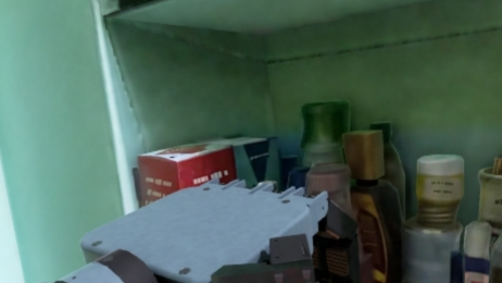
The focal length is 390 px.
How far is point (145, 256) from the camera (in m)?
0.19
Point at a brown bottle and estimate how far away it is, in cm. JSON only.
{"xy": [371, 198], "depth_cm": 36.0}
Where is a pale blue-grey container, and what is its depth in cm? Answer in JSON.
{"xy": [431, 244], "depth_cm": 34.8}
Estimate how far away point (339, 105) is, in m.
0.41
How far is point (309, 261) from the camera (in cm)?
16.3
